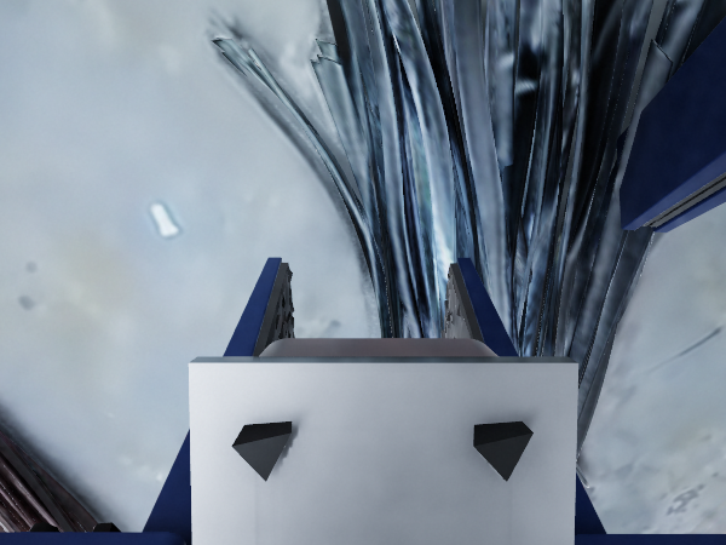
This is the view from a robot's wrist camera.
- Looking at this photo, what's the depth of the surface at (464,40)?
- The depth is 13.0 cm.
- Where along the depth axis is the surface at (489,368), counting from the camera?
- About 3.8 cm from the camera.
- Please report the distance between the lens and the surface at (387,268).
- Its depth is about 16.2 cm.
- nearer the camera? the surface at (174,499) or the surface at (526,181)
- The surface at (174,499), I think.
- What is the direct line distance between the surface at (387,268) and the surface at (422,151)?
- Around 3.5 cm, point to point.
